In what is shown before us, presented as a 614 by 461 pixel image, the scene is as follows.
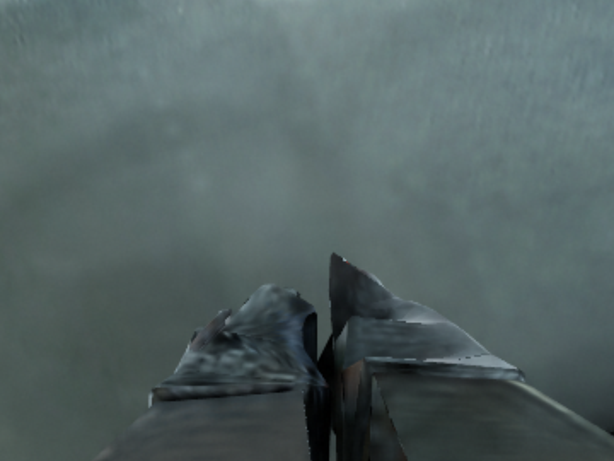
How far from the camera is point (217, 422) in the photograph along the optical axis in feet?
0.359

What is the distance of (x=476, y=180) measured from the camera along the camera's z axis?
263 mm

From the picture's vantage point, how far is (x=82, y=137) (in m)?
0.253

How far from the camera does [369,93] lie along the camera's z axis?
9.94 inches

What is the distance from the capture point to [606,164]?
0.263 m

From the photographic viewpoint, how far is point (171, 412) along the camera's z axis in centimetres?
11.2

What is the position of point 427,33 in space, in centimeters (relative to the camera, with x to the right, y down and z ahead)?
(1.9, -3.2, 24.8)

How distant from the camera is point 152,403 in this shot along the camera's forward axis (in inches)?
4.51

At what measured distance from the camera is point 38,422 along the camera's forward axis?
28.5cm

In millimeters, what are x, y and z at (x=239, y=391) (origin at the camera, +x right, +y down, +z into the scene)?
(-5, 12, 116)

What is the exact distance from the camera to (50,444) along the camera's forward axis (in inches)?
11.34
